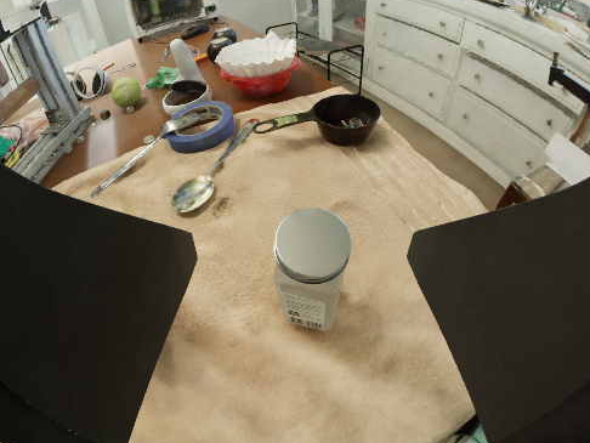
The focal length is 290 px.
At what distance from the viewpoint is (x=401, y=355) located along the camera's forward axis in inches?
8.19

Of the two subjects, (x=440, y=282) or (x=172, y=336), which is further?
(x=172, y=336)

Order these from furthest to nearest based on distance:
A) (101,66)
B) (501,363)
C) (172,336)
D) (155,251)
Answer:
(101,66) > (172,336) > (155,251) > (501,363)

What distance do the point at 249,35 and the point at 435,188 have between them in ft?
2.351

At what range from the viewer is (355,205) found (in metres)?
0.302

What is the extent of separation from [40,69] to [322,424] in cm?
68.0

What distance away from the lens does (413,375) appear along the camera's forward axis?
0.196 metres

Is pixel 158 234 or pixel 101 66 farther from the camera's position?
pixel 101 66

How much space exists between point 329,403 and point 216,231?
0.643 ft

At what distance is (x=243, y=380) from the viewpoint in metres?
0.204

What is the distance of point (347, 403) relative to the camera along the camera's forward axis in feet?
0.620

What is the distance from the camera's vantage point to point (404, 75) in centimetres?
156.6

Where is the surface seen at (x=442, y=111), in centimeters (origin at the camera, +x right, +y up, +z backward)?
(88.3, 63.9, -146.6)

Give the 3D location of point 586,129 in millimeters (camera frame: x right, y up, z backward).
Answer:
(1263, 354, -731)

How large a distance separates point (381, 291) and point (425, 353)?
6.8 centimetres

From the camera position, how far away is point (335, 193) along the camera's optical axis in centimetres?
31.2

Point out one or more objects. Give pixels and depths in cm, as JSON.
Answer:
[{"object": "jar lid", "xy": [315, 243], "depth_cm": 15.3}, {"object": "metal frame rack", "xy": [44, 62], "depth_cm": 32.0}, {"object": "drawer", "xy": [504, 142], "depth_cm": 118.8}, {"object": "metal spoon", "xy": [186, 119], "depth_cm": 38.1}, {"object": "black measuring cup", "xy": [333, 117], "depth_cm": 39.1}]

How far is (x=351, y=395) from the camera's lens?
0.193 metres
